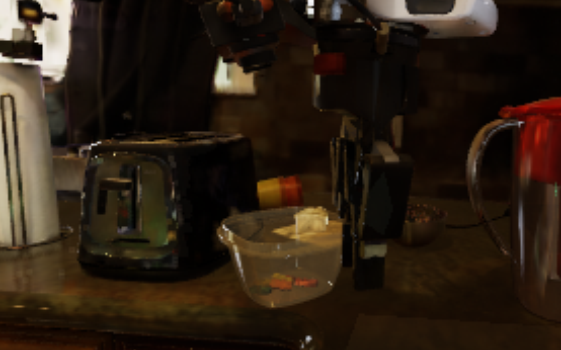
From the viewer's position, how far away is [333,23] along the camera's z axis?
0.26 metres

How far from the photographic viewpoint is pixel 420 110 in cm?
99.7

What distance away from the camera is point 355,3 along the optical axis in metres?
0.19

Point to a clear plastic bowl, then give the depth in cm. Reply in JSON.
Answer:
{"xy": [296, 259], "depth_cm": 50.0}

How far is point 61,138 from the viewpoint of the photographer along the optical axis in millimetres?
1381

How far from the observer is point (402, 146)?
103.1 centimetres

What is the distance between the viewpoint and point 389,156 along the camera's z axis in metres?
0.24

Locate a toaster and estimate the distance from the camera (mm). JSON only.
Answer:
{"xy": [130, 203], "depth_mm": 647}

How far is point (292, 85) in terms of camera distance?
1113mm

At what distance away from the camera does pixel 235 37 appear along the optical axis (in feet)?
0.70
